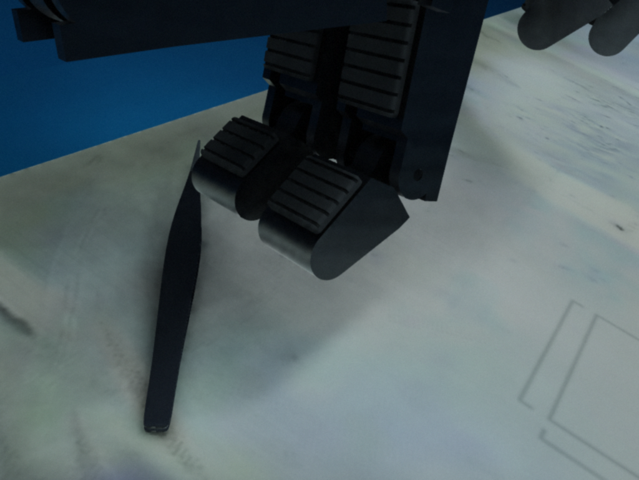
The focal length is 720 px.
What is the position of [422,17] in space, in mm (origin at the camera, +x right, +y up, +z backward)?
(23, 49, -159)

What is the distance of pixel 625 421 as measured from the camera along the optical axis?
0.747 feet

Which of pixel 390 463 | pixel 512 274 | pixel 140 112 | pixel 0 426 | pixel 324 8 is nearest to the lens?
pixel 324 8

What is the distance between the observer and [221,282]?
8.65 inches

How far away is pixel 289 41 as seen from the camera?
0.19 metres

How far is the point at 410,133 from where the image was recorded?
168 mm

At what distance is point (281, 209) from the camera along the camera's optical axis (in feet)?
0.57

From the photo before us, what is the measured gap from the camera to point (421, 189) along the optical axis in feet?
0.58

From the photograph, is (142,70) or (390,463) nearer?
(390,463)

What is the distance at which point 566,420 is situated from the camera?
219mm

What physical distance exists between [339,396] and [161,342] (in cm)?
5.0

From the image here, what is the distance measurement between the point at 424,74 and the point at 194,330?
0.302 feet

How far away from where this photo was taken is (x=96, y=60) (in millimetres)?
1963

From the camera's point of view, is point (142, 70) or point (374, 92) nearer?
point (374, 92)

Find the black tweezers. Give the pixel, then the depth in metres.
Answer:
(168,335), 0.188 metres

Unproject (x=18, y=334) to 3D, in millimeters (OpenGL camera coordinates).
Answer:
(-74, -23, -179)

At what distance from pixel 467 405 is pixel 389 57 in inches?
4.07

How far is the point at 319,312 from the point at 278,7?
13.2cm
